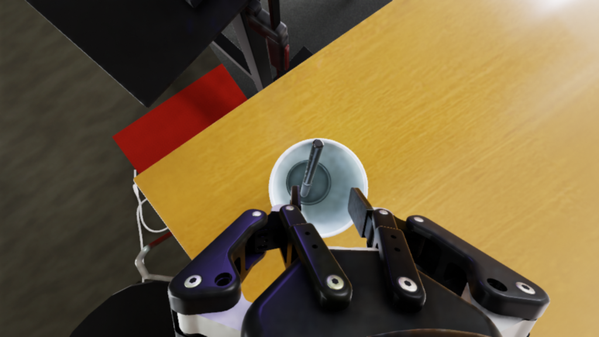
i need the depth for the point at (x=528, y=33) 13.7 inches
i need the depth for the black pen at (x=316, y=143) 7.7 inches
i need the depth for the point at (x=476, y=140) 13.4 inches
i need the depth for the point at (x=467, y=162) 13.4 inches
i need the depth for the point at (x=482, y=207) 13.4 inches
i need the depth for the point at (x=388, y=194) 13.1 inches
